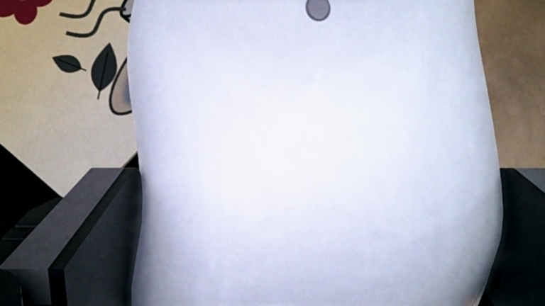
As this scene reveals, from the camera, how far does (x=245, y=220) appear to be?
7.9 centimetres

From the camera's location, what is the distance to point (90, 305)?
0.071 m

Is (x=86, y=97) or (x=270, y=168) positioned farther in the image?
(x=86, y=97)

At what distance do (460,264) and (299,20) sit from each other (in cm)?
4.2

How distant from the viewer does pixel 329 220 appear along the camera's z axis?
0.079m

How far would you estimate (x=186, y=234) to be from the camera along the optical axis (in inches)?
3.18

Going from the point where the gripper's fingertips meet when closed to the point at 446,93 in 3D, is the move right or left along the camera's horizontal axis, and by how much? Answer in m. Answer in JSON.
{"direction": "right", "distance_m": 0.017}

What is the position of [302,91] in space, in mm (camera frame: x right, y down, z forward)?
(4, -8, 85)

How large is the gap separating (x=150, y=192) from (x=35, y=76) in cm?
28.4

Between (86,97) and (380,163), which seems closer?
(380,163)

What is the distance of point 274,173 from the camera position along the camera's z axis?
0.265 ft

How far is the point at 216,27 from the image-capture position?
0.091m

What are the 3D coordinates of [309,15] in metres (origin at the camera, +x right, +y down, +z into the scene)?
(0.006, -0.021, 0.093)

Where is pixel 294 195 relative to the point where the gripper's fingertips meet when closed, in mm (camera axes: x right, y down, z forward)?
(-4, -7, -17)

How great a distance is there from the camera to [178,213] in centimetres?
8.2

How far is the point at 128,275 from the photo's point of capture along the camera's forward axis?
8.9 centimetres

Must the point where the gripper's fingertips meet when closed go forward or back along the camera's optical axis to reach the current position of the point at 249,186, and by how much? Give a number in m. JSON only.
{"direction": "back", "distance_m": 0.017}

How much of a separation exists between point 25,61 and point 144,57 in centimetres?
28.3

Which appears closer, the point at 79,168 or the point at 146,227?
the point at 146,227

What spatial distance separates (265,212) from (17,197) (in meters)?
0.278

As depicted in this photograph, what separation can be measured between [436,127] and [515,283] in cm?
2.6

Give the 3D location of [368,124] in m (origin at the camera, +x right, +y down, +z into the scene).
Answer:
(0.013, -0.004, 0.083)

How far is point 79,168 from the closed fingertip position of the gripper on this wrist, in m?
0.253

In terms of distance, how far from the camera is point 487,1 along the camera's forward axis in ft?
1.042

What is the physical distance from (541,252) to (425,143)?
0.067ft
